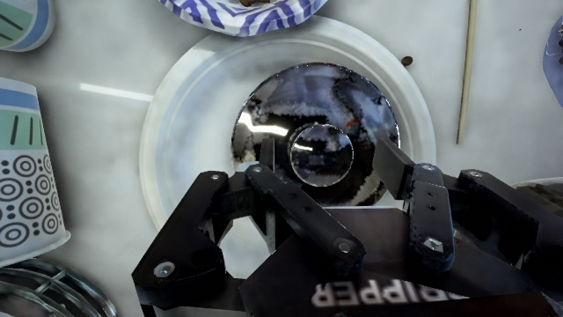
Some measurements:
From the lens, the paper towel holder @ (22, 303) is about 192 millimeters away.
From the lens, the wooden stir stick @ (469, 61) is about 206 millimeters away.
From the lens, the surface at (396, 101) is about 194 millimeters away.
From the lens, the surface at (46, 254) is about 220 millimeters away.
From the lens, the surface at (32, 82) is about 197 millimeters away.
